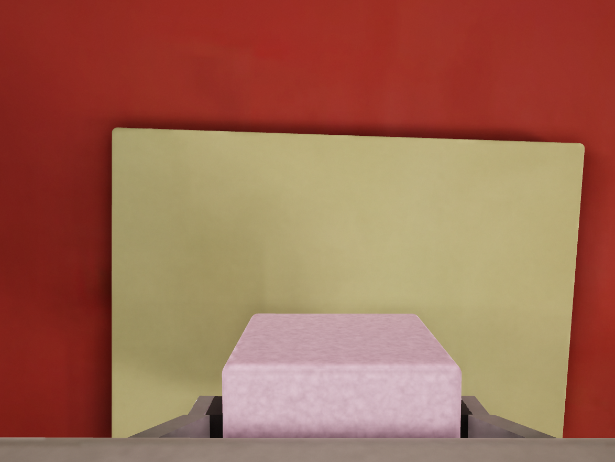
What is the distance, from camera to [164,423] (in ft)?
0.459

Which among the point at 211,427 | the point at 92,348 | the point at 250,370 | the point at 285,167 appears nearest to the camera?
the point at 250,370

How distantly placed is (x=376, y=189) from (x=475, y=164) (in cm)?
4.3

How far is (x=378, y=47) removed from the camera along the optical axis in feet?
0.772

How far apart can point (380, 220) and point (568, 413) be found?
0.134 metres

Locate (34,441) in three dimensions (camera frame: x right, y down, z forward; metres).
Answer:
(-0.060, 0.046, 0.113)

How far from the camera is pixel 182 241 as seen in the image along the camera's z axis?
0.223 m

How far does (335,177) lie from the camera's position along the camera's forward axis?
0.220 meters

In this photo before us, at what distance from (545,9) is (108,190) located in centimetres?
21.6

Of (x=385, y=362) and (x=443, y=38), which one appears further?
(x=443, y=38)

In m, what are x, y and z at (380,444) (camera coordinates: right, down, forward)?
(0.015, 0.045, 0.109)

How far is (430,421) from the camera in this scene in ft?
0.412

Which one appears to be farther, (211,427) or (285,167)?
(285,167)

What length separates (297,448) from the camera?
10.8 centimetres

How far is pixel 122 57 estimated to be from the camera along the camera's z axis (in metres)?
0.239

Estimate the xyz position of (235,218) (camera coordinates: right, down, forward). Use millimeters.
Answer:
(-31, -5, 222)

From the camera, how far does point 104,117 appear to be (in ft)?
0.790

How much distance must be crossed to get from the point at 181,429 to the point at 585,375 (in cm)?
19.8

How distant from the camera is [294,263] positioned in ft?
0.731

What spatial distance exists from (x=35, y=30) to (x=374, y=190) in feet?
0.560

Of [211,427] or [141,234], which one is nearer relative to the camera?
[211,427]

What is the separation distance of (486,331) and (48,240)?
0.672 ft

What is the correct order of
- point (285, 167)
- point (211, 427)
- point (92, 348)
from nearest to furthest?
point (211, 427) < point (285, 167) < point (92, 348)
